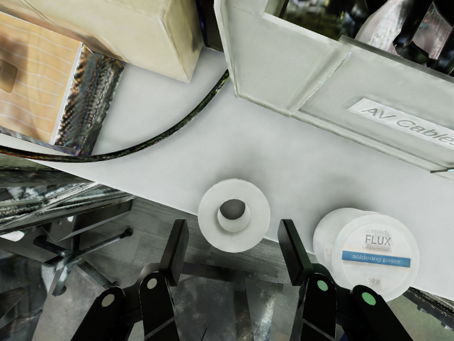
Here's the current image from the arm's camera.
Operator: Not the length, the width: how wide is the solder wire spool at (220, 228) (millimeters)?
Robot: 51 mm
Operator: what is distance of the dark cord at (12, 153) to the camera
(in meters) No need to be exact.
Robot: 0.10 m
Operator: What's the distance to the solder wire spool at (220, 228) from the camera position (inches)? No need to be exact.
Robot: 4 in
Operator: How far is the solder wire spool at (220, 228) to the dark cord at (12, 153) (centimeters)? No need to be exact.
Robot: 14 cm
